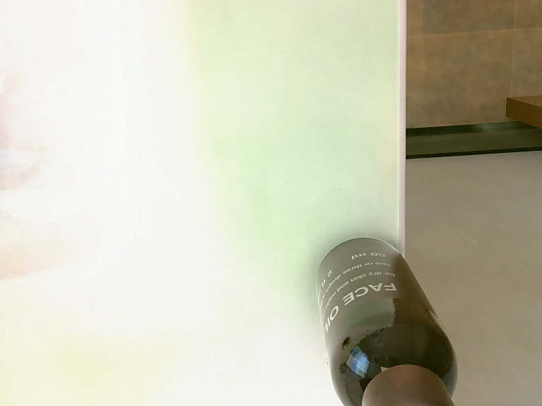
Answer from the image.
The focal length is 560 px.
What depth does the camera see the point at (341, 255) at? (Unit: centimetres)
21.0 centimetres
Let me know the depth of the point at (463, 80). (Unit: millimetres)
1063 millimetres
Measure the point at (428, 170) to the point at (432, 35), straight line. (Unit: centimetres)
32.4 centimetres
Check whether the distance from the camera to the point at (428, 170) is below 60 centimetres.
nope
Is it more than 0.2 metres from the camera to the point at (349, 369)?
nope
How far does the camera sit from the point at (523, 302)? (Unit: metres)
0.436 metres
